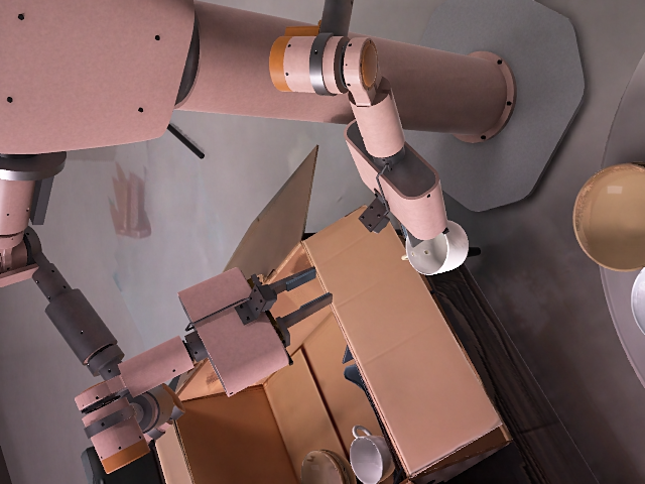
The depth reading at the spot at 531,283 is 1.56 m.
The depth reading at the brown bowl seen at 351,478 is 1.35 m.
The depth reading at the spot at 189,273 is 2.76 m.
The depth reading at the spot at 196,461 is 1.46 m.
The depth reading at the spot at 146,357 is 0.81 m.
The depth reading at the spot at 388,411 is 0.99 m.
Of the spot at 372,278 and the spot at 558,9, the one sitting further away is the spot at 558,9.
